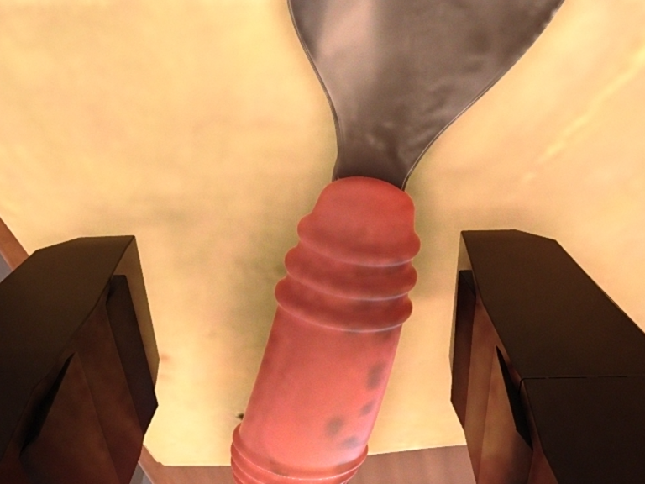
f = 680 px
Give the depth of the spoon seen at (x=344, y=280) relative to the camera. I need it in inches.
Its depth is about 3.5 in.
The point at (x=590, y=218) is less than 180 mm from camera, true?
Yes.
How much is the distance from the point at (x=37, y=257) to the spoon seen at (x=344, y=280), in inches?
~1.5 in
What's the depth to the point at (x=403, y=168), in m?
Its depth is about 0.087 m.
